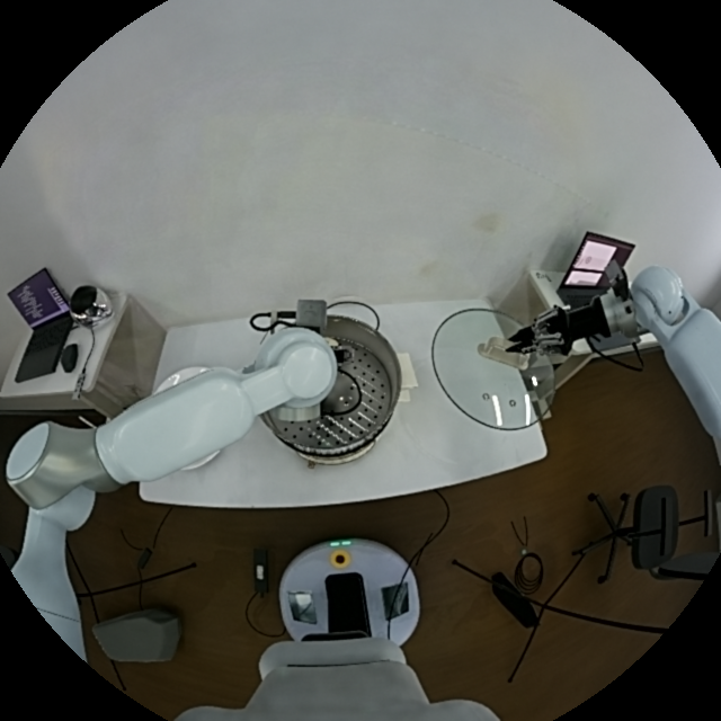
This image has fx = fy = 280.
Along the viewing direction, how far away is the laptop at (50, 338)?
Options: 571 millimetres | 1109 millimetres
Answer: 571 millimetres
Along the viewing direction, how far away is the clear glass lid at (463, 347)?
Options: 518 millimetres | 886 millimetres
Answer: 518 millimetres
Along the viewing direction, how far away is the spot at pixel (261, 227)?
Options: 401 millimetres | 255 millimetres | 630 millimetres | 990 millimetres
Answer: 630 millimetres
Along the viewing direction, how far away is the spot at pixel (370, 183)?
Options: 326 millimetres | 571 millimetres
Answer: 571 millimetres
